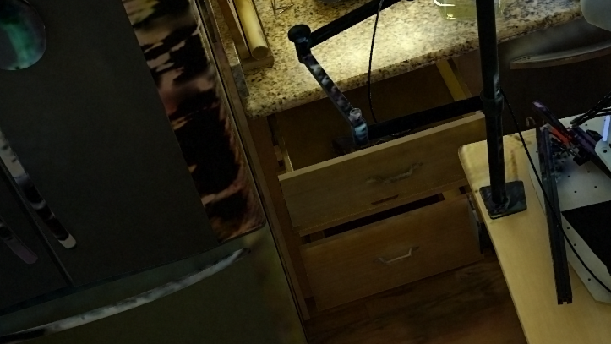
### In terms of depth, which comes first from the camera: the rolling pin at 262,49 or point 473,309?
The rolling pin at 262,49

### What's the camera's distance to point 342,146?
230 cm

### Does the long brown board at 231,21 fall at a range of less than 400 cm from the camera? Yes or no?
Yes

### In the actual world, the long brown board at 231,21 is how far from point 342,146?
38 cm

### camera to point 421,89 longer than camera to point 102,69? Yes or no?
Yes

### Distance of point 593,101 from the lens?
248 cm

